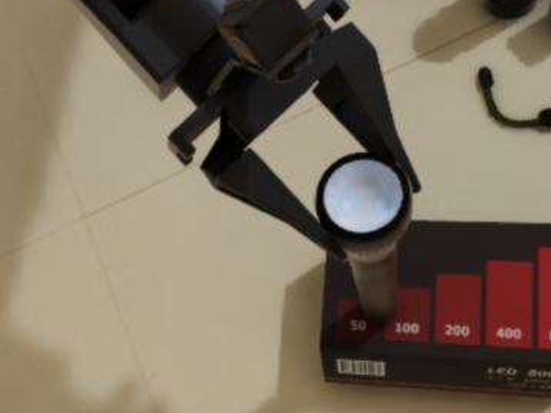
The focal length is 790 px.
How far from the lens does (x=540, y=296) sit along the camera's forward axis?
60.8 centimetres

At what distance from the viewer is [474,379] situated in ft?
2.055

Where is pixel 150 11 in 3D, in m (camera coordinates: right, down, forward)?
(-0.057, -0.087, 0.361)

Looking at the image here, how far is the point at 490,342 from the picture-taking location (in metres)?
0.601

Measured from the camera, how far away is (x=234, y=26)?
0.293 m

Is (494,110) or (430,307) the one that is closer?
(430,307)

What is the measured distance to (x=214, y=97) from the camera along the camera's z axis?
1.186ft

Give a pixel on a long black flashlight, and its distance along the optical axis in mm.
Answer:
(360, 182), 401 mm

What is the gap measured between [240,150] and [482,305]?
0.306m

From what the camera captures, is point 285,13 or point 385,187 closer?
point 285,13

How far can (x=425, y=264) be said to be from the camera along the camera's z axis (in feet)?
2.065

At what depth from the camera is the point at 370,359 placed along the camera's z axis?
0.621 m

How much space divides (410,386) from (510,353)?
3.62 inches

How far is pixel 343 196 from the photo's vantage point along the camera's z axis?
15.75 inches

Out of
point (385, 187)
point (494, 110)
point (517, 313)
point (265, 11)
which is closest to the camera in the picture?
point (265, 11)

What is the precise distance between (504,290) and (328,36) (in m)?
0.319

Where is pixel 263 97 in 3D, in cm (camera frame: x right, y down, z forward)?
(-0.5, -4.9, 36.4)

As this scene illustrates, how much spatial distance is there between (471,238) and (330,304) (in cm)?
12.2
